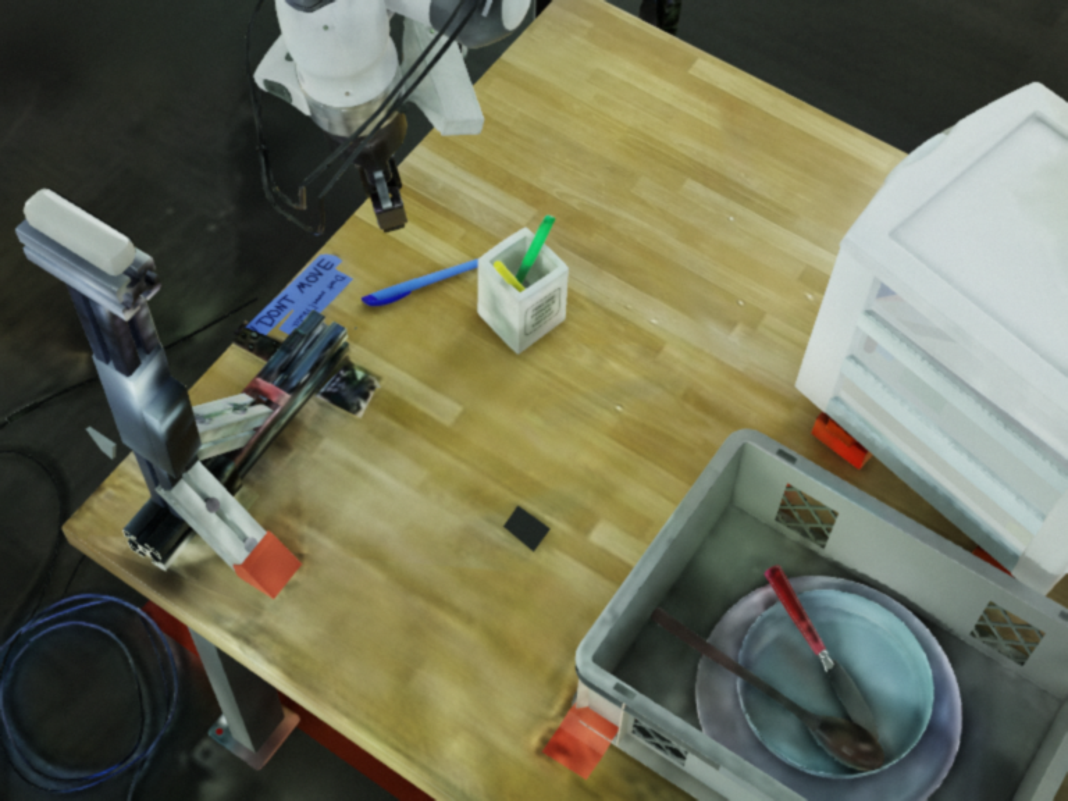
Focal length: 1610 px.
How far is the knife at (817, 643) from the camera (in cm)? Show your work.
Actual size ≈ 18.0 cm
Edges: (771, 566), (875, 738)
Size in the image = sqrt((875 - 771)^2 + (738 - 566)^2) = 201 px
Depth = focal length * actual size / size in the image = 1610 * 18.0 / 201 = 144.2 cm
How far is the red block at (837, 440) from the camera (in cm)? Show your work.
Actual size ≈ 6.4 cm
Edges: (816, 421), (864, 464)
Size in the image = sqrt((864 - 816)^2 + (464 - 421)^2) = 64 px
Depth = focal length * actual size / size in the image = 1610 * 6.4 / 64 = 161.0 cm
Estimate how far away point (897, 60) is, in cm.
292.2
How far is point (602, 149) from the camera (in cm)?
182.4
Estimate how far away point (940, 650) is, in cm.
149.5
